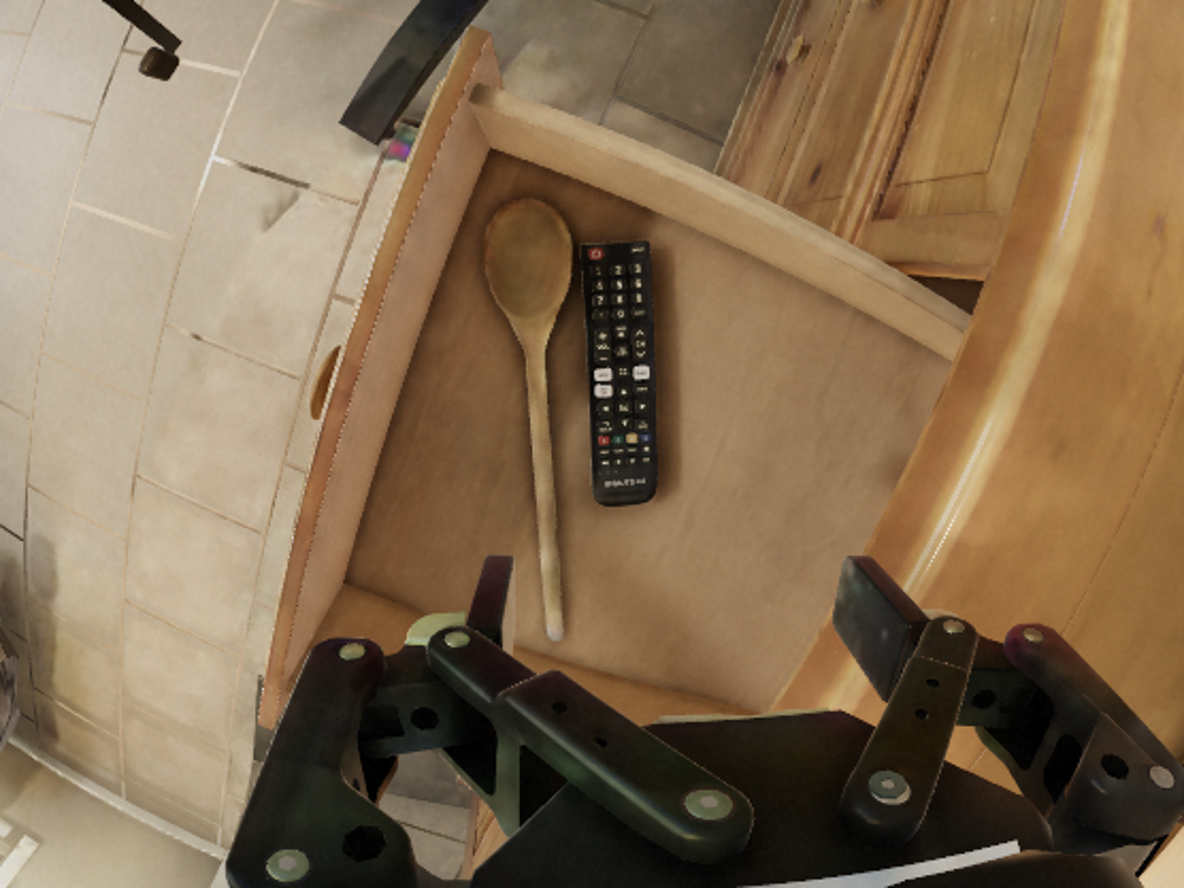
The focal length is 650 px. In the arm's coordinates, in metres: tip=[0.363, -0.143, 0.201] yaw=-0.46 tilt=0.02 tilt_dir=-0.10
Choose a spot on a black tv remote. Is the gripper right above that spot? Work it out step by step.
Black tv remote: pixel (610, 290)
Spot straight below the gripper: (605, 395)
Offset right in the image ≈ 0.001 m
Offset up in the image ≈ 0.064 m
Image right, in the arm's axes = (cos(yaw), sin(yaw)) = (cos(-0.46), sin(-0.46)) = (0.896, -0.444)
Image up, in the arm's axes = (-sin(yaw), cos(yaw)) = (0.444, 0.896)
Move = offset right · image right + offset up · image up = 0.001 · (0.896, -0.444) + 0.064 · (0.444, 0.896) = (0.029, 0.057) m
New position = tip + move = (0.363, -0.143) + (0.029, 0.057) = (0.392, -0.086) m
Length of the move = √(0.029² + 0.057²) = 0.064 m
Lined up (within 0.02 m)? 0.064 ≥ 0.02, so no
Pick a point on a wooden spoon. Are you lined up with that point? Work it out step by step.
Wooden spoon: pixel (533, 294)
Spot straight below the gripper: (605, 395)
Offset right in the image ≈ -0.045 m
Offset up in the image ≈ 0.060 m
Image right, in the arm's axes = (cos(yaw), sin(yaw)) = (cos(-0.46), sin(-0.46)) = (0.896, -0.444)
Image up, in the arm's axes = (-sin(yaw), cos(yaw)) = (0.444, 0.896)
Move = offset right · image right + offset up · image up = -0.045 · (0.896, -0.444) + 0.060 · (0.444, 0.896) = (-0.014, 0.074) m
New position = tip + move = (0.363, -0.143) + (-0.014, 0.074) = (0.349, -0.069) m
Length of the move = √((-0.014)² + 0.074²) = 0.075 m
Lined up (within 0.02 m)? 0.075 ≥ 0.02, so no
